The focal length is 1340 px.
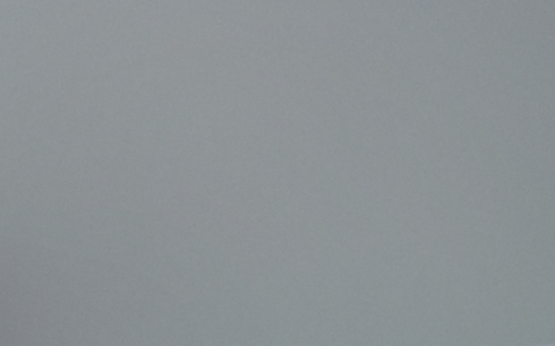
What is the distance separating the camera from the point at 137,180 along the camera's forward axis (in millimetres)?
1203

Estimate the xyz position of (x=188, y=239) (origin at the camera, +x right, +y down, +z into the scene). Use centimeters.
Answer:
(-8.1, 6.1, 122.4)

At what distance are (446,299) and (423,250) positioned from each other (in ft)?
0.18

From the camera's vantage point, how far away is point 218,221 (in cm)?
122.3

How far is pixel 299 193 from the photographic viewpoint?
48.32 inches

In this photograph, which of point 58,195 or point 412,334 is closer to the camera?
point 58,195

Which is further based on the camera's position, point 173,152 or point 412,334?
point 412,334

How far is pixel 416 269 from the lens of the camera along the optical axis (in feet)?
4.14

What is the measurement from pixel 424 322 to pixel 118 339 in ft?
0.95

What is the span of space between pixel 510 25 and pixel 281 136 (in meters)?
0.23

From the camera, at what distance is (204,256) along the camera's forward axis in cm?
123.0

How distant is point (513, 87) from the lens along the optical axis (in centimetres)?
122.9

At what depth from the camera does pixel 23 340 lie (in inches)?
48.33

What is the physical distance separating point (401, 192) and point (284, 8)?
0.672 feet

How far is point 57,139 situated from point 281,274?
243 millimetres

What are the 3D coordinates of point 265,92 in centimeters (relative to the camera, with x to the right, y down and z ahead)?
(-1.1, -7.2, 119.8)

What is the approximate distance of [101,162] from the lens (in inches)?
47.01

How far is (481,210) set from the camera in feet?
4.12

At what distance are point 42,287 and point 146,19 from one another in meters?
0.27

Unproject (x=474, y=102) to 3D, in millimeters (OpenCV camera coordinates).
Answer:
(179, -64, 1228)
